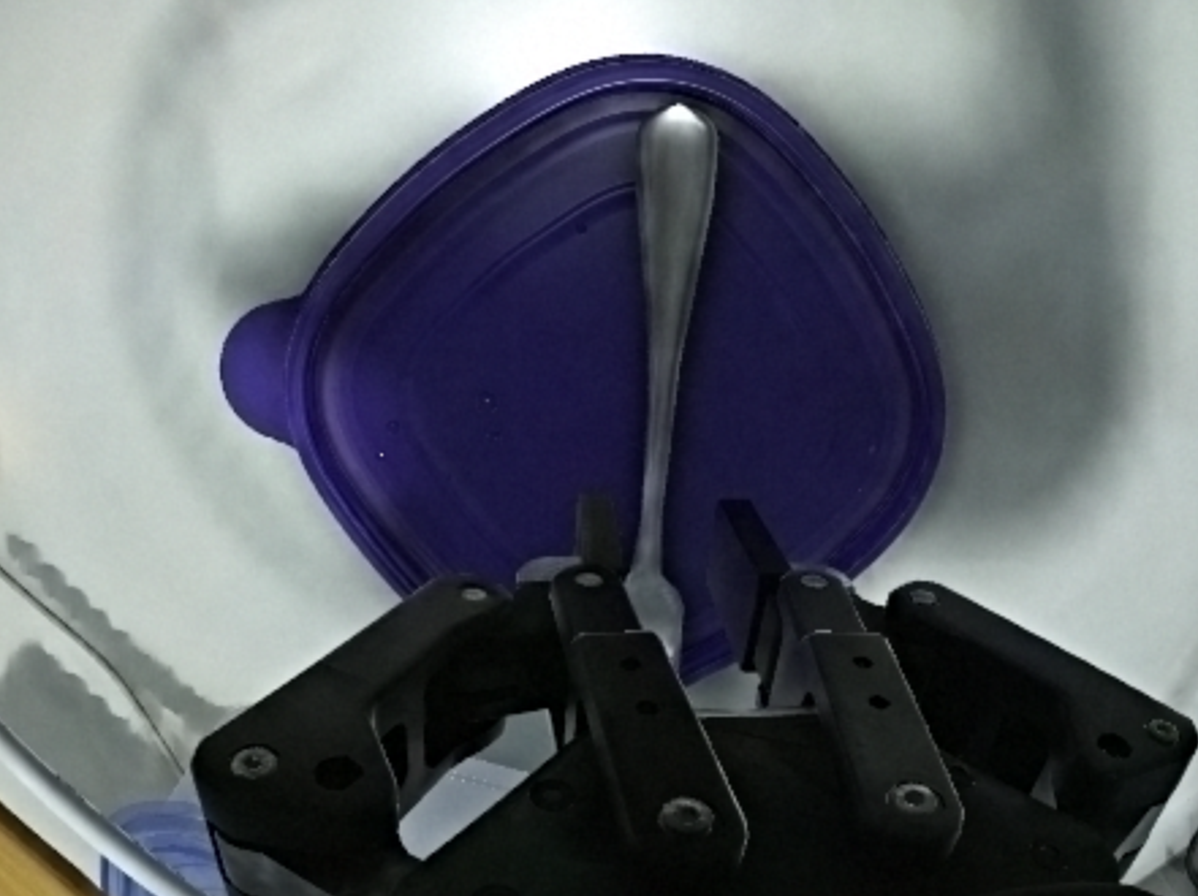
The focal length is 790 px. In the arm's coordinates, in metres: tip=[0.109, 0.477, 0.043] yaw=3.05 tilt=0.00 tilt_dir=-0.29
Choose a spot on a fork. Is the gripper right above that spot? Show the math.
Fork: pixel (672, 191)
Spot straight below the gripper: (638, 459)
Error right in the image ≈ 0.002 m
Error up in the image ≈ 0.074 m
Image right, in the arm's axes = (cos(yaw), sin(yaw)) = (cos(3.05), sin(3.05)) = (-0.996, 0.091)
Image up, in the arm's axes = (-sin(yaw), cos(yaw)) = (-0.091, -0.996)
Move = error right * image right + error up * image up = 0.002 * (-0.996, 0.091) + 0.074 * (-0.091, -0.996) = (-0.009, -0.074) m
New position = tip + move = (0.109, 0.477) + (-0.009, -0.074) = (0.100, 0.403) m
Length of the move = sqrt((-0.009)^2 + (-0.074)^2) = 0.075 m
Lined up (within 0.02 m)? 0.075 >= 0.02, so no
